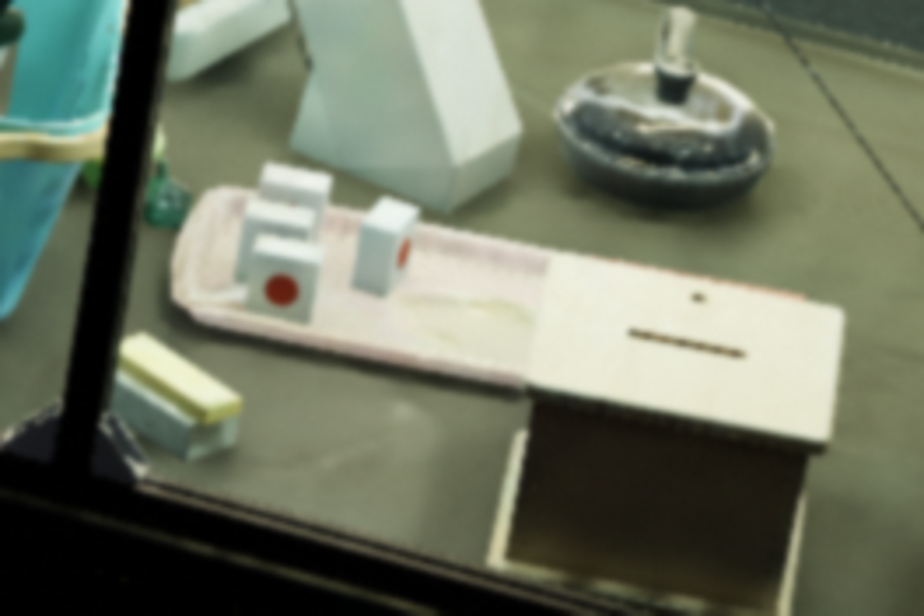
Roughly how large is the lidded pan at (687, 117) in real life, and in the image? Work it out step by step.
Physical span ≈ 11.0 cm
Edges: (560, 115), (763, 115)
Span in pixels = 763 - 560 = 203 px
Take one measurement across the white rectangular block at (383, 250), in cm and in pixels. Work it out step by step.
Physical span ≈ 5.1 cm
Edges: (375, 297), (393, 200)
Span in pixels = √((393 - 375)² + (297 - 200)²) = 99 px
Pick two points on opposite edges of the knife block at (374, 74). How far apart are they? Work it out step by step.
Physical span ≈ 10.6 cm
Edges: (301, 100), (489, 36)
Span in pixels = √((489 - 301)² + (100 - 36)²) = 199 px
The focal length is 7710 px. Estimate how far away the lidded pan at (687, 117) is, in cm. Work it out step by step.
Distance from the camera = focal length · physical span / span in pixels = 7710 · 11.0 / 203 = 417.8 cm
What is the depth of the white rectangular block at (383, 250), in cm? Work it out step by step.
Distance from the camera = focal length · physical span / span in pixels = 7710 · 5.1 / 99 = 397.2 cm
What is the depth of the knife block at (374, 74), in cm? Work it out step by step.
Distance from the camera = focal length · physical span / span in pixels = 7710 · 10.6 / 199 = 410.7 cm
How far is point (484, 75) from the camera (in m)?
4.100
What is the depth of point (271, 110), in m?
4.157
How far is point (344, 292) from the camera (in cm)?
396.5
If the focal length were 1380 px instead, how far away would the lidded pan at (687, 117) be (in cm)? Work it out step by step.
Distance from the camera = focal length · physical span / span in pixels = 1380 · 11.0 / 203 = 74.8 cm
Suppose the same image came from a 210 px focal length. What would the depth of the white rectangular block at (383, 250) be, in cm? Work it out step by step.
Distance from the camera = focal length · physical span / span in pixels = 210 · 5.1 / 99 = 10.8 cm
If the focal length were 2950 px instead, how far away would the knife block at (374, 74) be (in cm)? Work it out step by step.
Distance from the camera = focal length · physical span / span in pixels = 2950 · 10.6 / 199 = 157.1 cm
